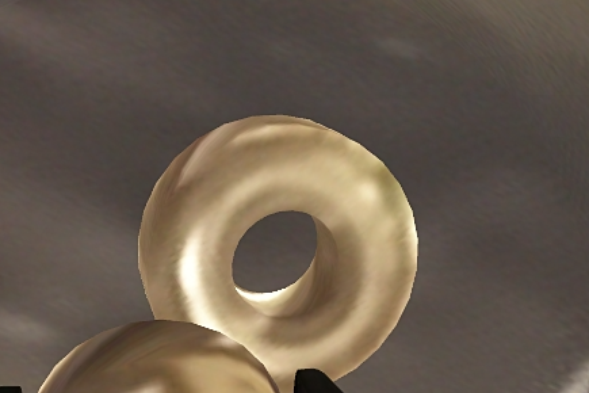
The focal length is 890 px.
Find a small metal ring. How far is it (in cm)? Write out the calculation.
Location: (354, 292)
Edge pixels: (162, 173), (399, 317)
Size in pixels = √((399 − 162)² + (317 − 173)²) = 277 px
Real size ≈ 4.1 cm
Depth = focal length × real size ÷ size in pixels = 890 × 4.1 ÷ 277 = 13.2 cm
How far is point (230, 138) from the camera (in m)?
0.12
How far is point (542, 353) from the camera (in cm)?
14.9
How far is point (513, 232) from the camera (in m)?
0.14
